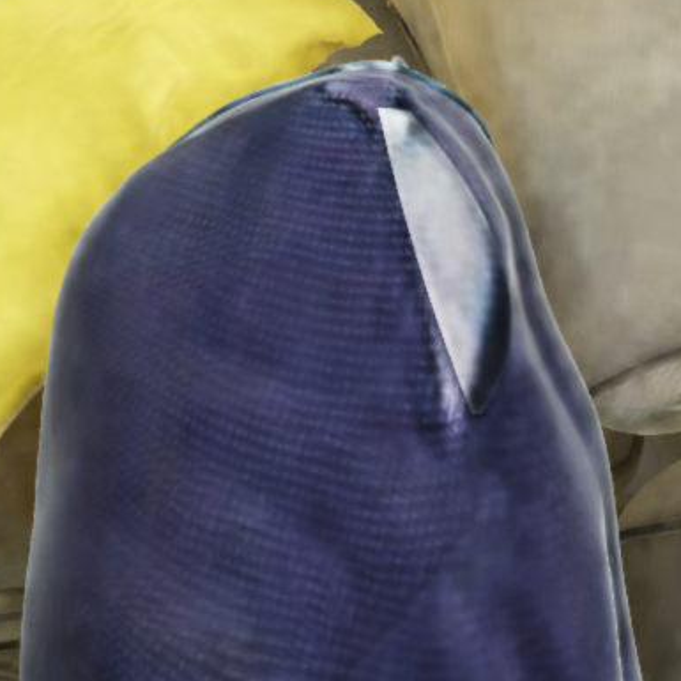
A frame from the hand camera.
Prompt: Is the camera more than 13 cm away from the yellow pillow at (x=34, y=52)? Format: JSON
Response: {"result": true}

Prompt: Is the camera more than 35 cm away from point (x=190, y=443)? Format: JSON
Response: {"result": false}

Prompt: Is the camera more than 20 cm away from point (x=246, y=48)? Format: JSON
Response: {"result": true}

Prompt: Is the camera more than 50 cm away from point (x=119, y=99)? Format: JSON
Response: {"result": false}

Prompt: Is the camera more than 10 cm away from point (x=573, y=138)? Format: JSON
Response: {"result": true}

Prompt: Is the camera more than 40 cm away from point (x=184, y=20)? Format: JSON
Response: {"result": false}

